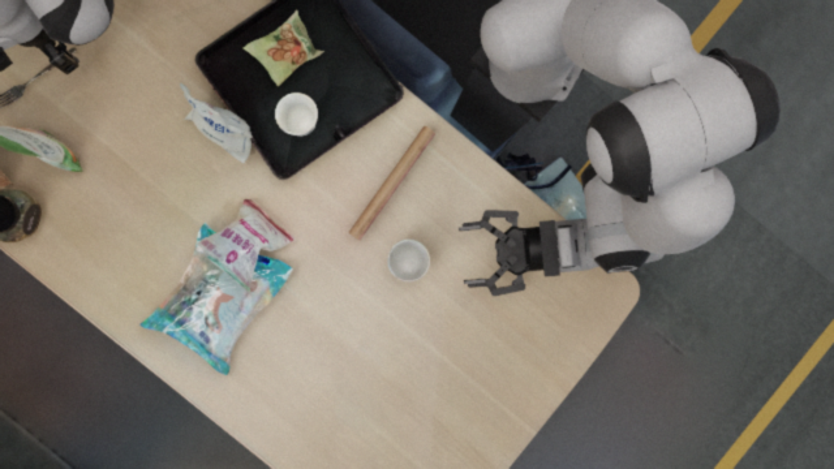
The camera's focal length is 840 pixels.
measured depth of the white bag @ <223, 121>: 4.6 ft.
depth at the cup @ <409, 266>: 5.0 ft.
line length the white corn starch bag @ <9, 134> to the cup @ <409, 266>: 2.3 ft.
